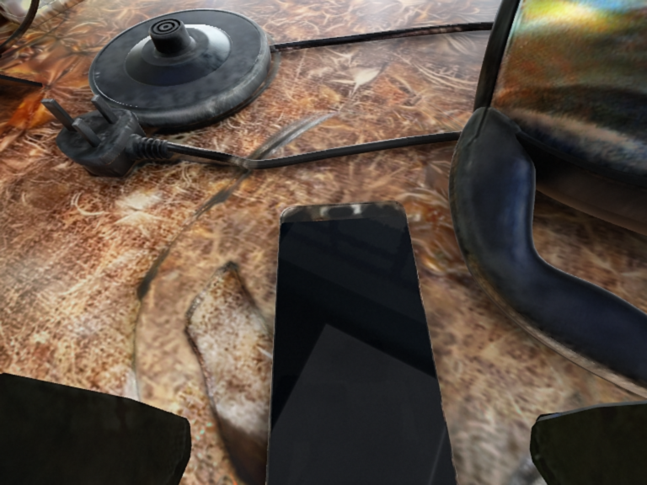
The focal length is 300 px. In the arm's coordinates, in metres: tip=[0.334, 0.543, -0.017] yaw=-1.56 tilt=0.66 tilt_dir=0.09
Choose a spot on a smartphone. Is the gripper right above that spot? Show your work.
Smartphone: pixel (360, 366)
Going straight down, the gripper lands at: (351, 409)
Offset right in the picture: about 0.004 m
Offset up in the picture: about 0.016 m
Picture right, in the arm's axes = (cos(yaw), sin(yaw)) = (cos(-1.56), sin(-1.56)) = (0.011, -1.000)
Picture up, in the arm's axes = (-sin(yaw), cos(yaw)) = (1.000, 0.011)
Move = offset right * picture right + offset up * picture up = 0.004 * (0.011, -1.000) + 0.016 * (1.000, 0.011) = (0.016, -0.004) m
Goal = tip + move = (0.334, 0.543) + (0.016, -0.004) = (0.350, 0.539) m
Length of the move = sqrt(0.016^2 + (-0.004)^2) = 0.016 m
Lined up (within 0.02 m)? 0.016 < 0.02, so yes
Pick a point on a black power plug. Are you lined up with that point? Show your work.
Black power plug: pixel (100, 140)
Going straight down, the gripper lands at: (351, 409)
Offset right in the picture: about -0.152 m
Offset up in the picture: about 0.150 m
Picture right, in the arm's axes = (cos(yaw), sin(yaw)) = (cos(-1.56), sin(-1.56)) = (0.011, -1.000)
Picture up, in the arm's axes = (-sin(yaw), cos(yaw)) = (1.000, 0.011)
Move = offset right * picture right + offset up * picture up = -0.152 * (0.011, -1.000) + 0.150 * (1.000, 0.011) = (0.148, 0.154) m
Goal = tip + move = (0.334, 0.543) + (0.148, 0.154) = (0.482, 0.697) m
Length of the move = sqrt(0.148^2 + 0.154^2) = 0.214 m
Lined up (within 0.02 m)? 0.214 >= 0.02, so no
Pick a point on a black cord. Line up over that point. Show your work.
Black cord: pixel (420, 141)
Going straight down, the gripper lands at: (351, 409)
Offset right in the picture: about 0.052 m
Offset up in the picture: about 0.153 m
Picture right, in the arm's axes = (cos(yaw), sin(yaw)) = (cos(-1.56), sin(-1.56)) = (0.011, -1.000)
Picture up, in the arm's axes = (-sin(yaw), cos(yaw)) = (1.000, 0.011)
Move = offset right * picture right + offset up * picture up = 0.052 * (0.011, -1.000) + 0.153 * (1.000, 0.011) = (0.154, -0.050) m
Goal = tip + move = (0.334, 0.543) + (0.154, -0.050) = (0.488, 0.493) m
Length of the move = sqrt(0.154^2 + (-0.050)^2) = 0.162 m
Lined up before moving (within 0.02 m)? 0.162 >= 0.02, so no
